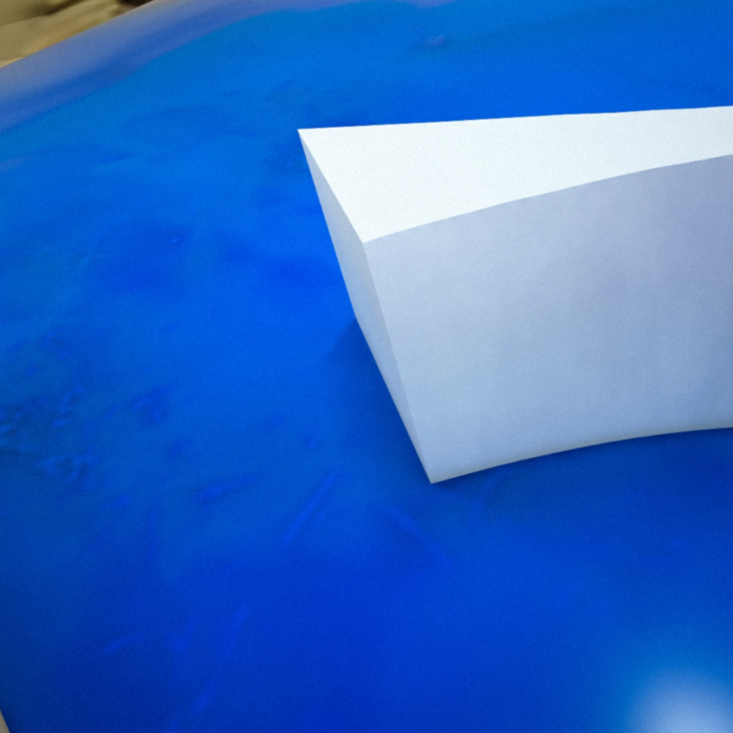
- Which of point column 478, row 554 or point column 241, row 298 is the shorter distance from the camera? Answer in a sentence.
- That would be point column 478, row 554.
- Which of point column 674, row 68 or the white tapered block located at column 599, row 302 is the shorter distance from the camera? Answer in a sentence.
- That would be the white tapered block located at column 599, row 302.
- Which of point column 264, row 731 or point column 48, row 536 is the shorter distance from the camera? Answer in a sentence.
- That would be point column 264, row 731.
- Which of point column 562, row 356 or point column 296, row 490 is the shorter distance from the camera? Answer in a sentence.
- That would be point column 562, row 356.
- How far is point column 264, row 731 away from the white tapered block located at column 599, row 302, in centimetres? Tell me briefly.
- Best guess: 17.8 cm.
